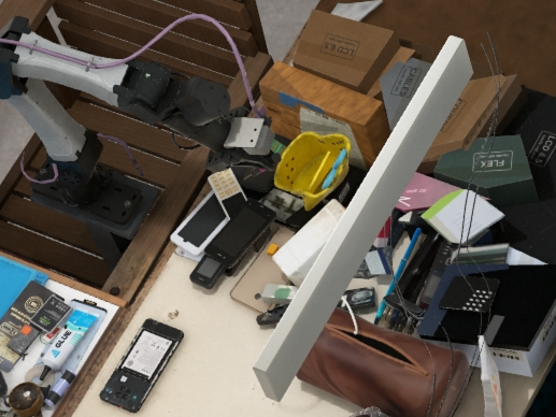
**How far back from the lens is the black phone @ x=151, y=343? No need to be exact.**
~4.6 m

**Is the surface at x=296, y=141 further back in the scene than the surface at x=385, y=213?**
Yes

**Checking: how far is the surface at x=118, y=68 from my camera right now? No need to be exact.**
~4.4 m

